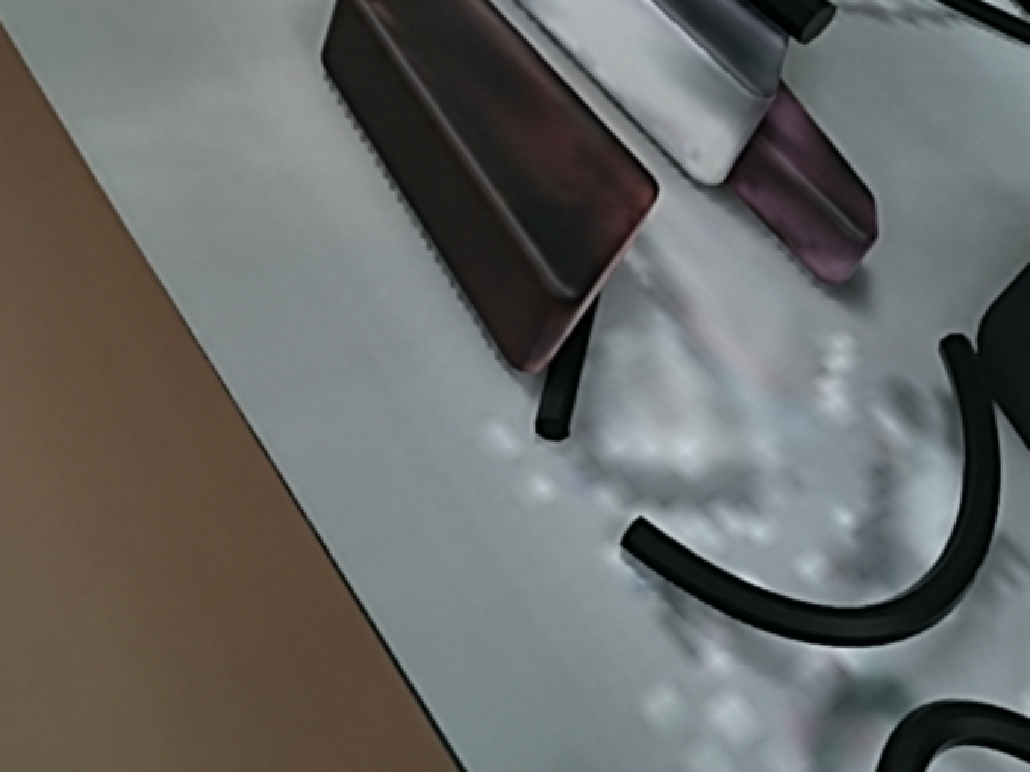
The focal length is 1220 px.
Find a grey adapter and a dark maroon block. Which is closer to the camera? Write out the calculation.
Grey adapter: at (708, 46), depth ≈ 22.3 cm
Dark maroon block: at (533, 238), depth ≈ 17.9 cm
Depths: 17.9 < 22.3
Answer: dark maroon block
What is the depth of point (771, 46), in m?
0.23
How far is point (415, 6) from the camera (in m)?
0.21
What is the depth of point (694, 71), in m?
0.23
